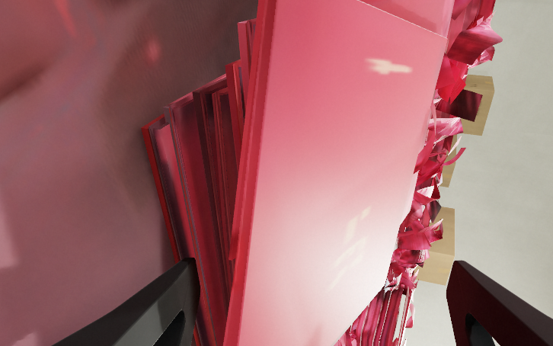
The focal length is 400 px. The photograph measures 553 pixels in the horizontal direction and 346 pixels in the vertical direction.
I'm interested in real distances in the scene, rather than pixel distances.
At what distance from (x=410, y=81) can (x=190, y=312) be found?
0.117m

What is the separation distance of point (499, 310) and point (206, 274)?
0.085 meters

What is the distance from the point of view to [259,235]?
9.6cm

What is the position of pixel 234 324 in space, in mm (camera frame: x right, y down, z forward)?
(-11, 40, 107)

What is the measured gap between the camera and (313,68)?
0.094 meters

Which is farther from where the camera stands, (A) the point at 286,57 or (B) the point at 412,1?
(B) the point at 412,1

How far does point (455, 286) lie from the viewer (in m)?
0.109

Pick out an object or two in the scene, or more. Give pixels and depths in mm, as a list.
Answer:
- red paper gift bag (331, 163): 117 mm

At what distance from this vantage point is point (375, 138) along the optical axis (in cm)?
14.2

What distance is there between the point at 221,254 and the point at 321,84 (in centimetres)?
6.3

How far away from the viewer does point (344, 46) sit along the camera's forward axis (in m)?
0.103

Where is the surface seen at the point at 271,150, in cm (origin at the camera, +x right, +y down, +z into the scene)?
(-0.1, -0.5, 8.9)

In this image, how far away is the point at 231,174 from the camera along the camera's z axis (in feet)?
0.366

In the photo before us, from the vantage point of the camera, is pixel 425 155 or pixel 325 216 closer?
pixel 325 216

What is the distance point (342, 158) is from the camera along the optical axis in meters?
0.123

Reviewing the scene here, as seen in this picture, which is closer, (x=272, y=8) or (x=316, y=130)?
(x=272, y=8)

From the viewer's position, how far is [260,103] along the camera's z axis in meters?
0.086

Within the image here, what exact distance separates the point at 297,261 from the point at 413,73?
9.1cm
